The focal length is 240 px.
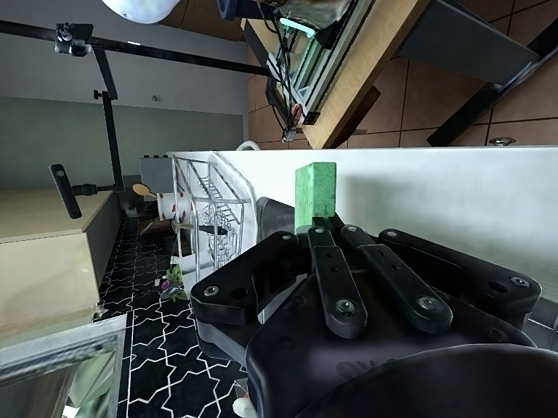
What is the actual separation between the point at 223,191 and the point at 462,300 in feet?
2.136

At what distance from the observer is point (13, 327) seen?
0.880 metres

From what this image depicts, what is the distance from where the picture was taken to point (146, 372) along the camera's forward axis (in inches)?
27.52

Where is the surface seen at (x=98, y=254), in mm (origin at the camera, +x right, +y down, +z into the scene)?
(-922, 232, 1200)

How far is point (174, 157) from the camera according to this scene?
25.38 inches

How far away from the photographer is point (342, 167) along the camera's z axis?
27.3 centimetres

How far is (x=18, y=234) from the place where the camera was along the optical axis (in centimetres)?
88.1

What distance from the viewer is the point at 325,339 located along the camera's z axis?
6.7cm

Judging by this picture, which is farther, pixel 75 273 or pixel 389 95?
pixel 389 95

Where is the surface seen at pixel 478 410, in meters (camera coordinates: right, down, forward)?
(0.025, 0.025, 0.030)

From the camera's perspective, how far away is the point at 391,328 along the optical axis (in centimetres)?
7.0

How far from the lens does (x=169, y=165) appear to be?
1675mm

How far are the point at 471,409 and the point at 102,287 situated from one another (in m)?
1.459

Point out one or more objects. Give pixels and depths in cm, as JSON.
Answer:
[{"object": "green sponge", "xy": [316, 193], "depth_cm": 14.5}, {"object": "metal dish rack", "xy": [216, 201], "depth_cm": 47.9}]

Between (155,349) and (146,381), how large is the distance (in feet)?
0.383

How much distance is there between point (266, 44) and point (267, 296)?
885 mm

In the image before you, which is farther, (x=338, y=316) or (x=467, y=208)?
(x=467, y=208)

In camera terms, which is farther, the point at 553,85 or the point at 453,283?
the point at 553,85
